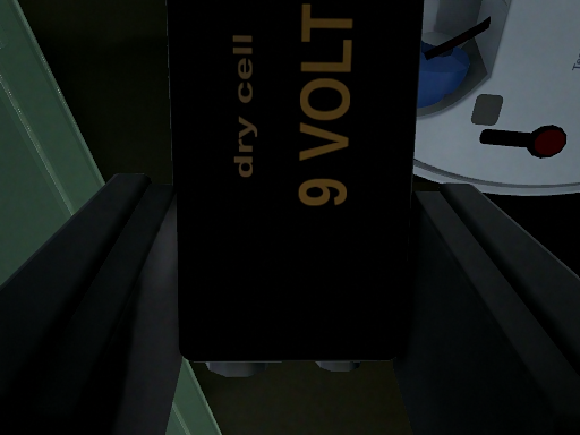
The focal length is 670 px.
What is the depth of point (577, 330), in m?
0.04
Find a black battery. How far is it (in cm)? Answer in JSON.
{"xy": [335, 97], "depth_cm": 6.7}
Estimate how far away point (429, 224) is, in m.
0.06
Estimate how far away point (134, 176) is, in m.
0.07
